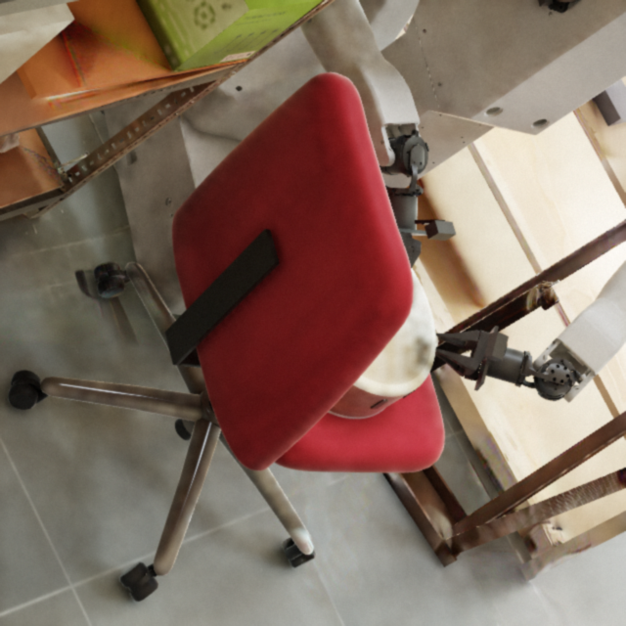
**Question:** Please report how much more distance separates the camera from the dark brown frame stand at 447,523 than from the red swivel chair at 258,325.
a) 2.3 feet b) 1.6 feet c) 3.4 feet
**Answer:** c)

**Question:** I'd like the distance from the camera to the point at 211,573.
a) 36.9 feet b) 13.7 feet c) 22.5 feet
**Answer:** b)

**Question:** Tell me the distance from the viewpoint to the point at 18,380.
a) 6.4 feet b) 13.2 feet
**Answer:** b)

**Question:** Tell me if the point at 525,561 is nearer to the camera than 30 feet.
a) Yes b) No
**Answer:** a)

